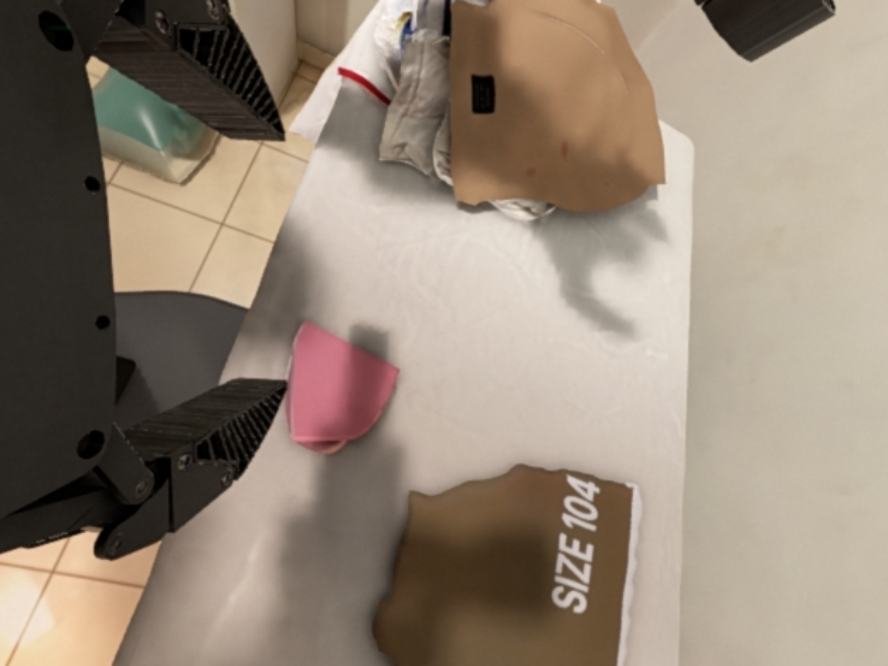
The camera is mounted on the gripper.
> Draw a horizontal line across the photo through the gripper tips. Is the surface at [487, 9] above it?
yes
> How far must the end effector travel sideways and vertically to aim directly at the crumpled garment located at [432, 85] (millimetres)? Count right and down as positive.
(+62, -173)
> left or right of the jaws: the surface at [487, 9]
right
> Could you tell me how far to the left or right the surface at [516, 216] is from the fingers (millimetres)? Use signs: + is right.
+149
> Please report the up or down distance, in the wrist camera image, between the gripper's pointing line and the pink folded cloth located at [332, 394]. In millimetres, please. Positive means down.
+100
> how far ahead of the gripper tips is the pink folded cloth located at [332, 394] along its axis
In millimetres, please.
89
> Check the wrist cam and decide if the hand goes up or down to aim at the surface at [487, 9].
up
